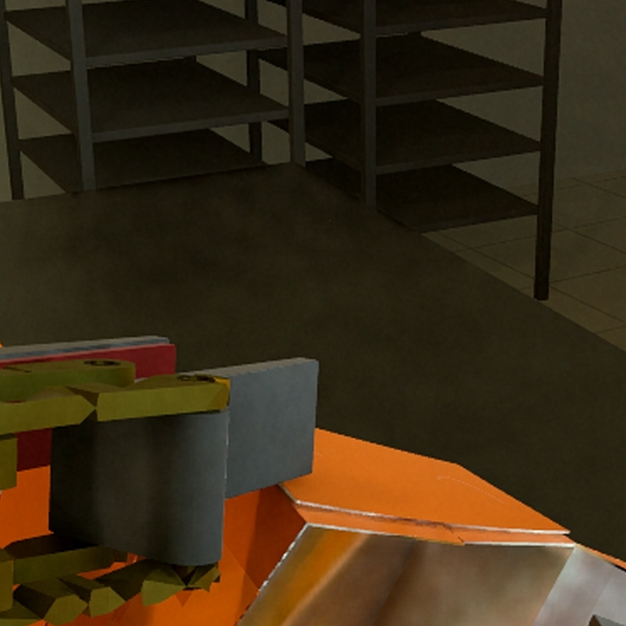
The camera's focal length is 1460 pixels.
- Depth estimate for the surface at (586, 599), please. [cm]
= 34.1
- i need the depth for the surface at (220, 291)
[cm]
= 135.2
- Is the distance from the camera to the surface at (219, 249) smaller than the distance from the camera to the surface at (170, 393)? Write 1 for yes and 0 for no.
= 0
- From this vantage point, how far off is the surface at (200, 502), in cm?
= 22.2
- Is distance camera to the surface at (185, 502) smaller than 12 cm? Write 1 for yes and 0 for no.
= 0
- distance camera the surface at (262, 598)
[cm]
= 35.2
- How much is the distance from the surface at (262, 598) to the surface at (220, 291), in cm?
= 100.7
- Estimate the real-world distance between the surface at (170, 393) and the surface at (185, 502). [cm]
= 1.8
